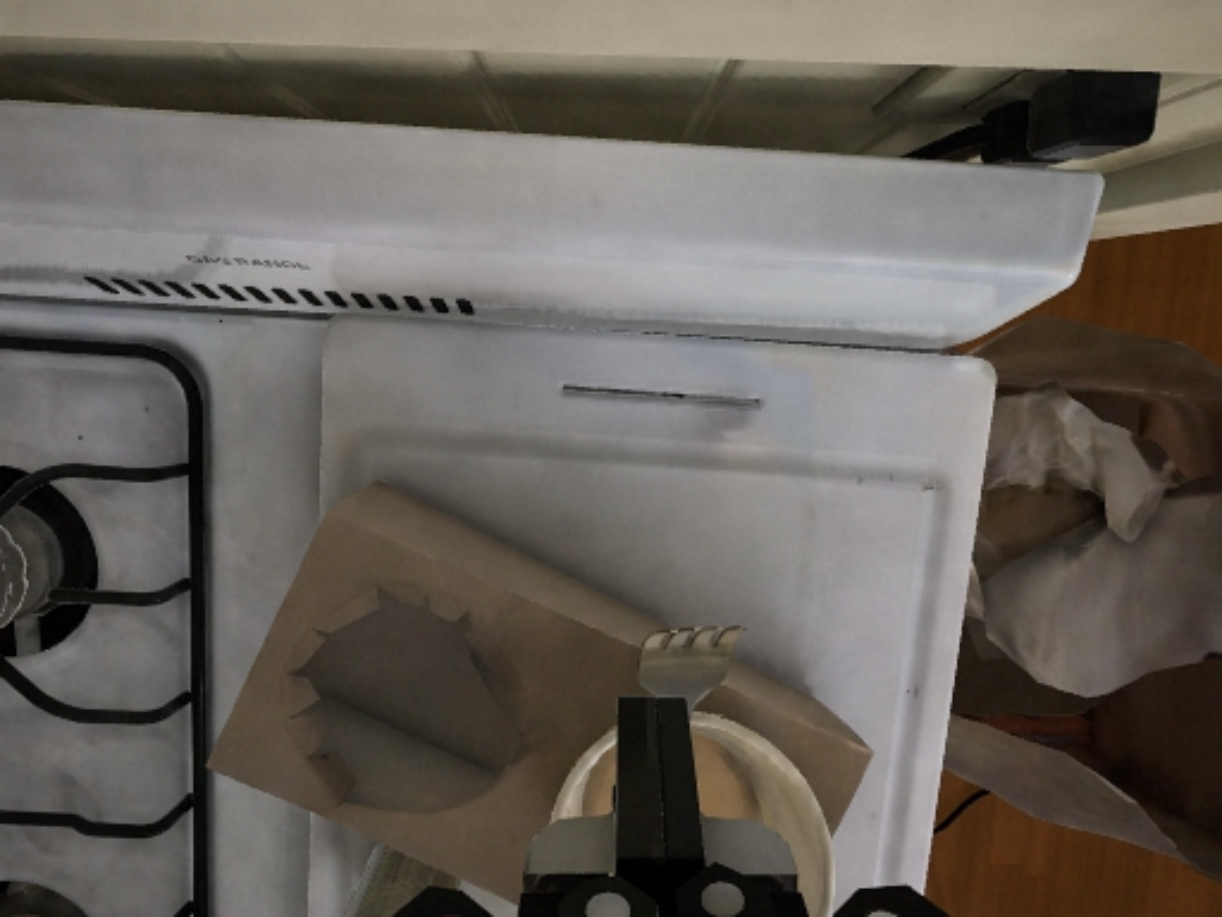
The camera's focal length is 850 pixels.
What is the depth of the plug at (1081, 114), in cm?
24.3
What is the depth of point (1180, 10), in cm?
16.7
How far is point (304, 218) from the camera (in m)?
0.289
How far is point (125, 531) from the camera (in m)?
0.433
